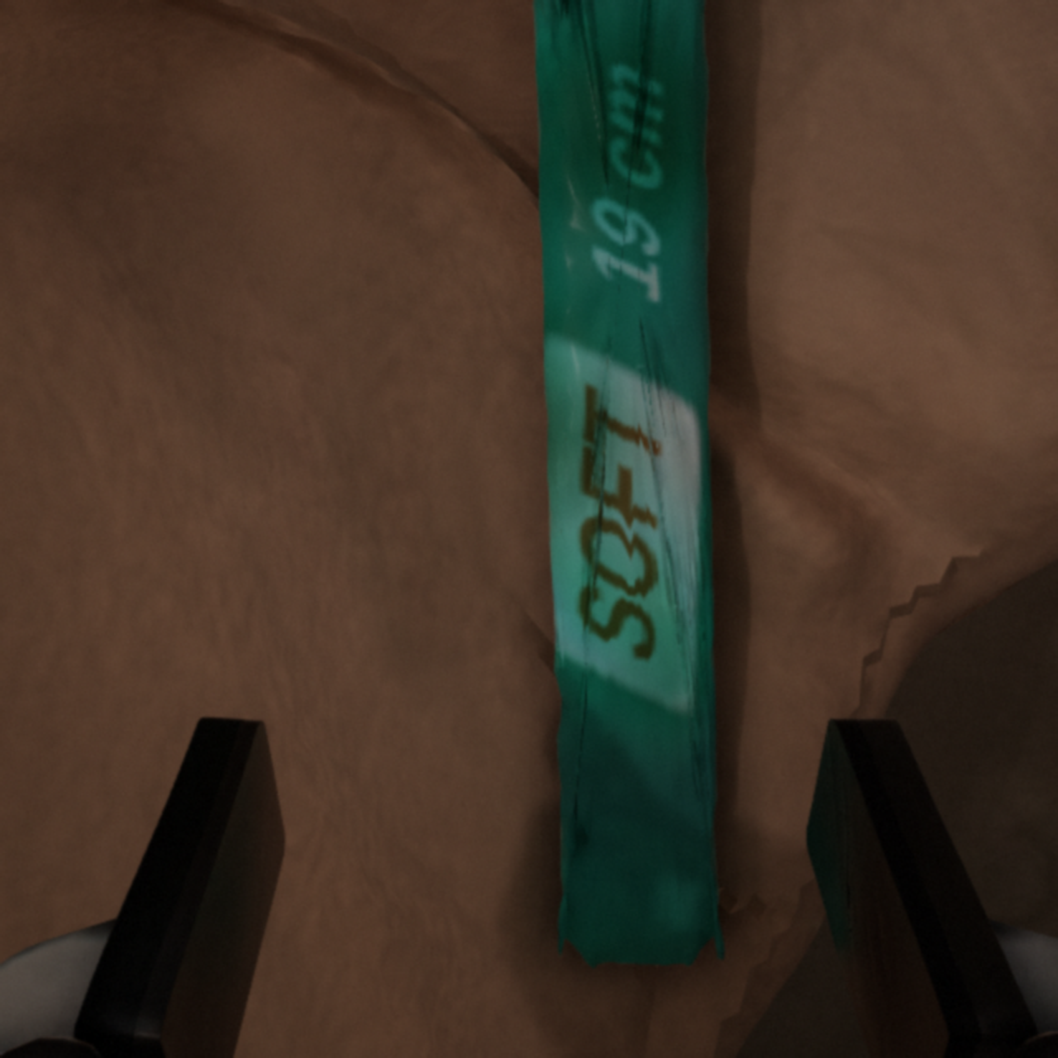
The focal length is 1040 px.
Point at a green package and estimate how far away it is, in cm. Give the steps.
Position in the image: (610, 724)
Edges: (549, 485), (710, 480)
Apparent size = sqrt((710 - 549)^2 + (485 - 480)^2) = 161 px
Real size ≈ 2.8 cm
Depth = focal length * real size / apparent size = 1040 * 2.8 / 161 = 18.1 cm
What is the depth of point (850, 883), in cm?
10.7
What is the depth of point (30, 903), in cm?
21.0
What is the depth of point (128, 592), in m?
0.21
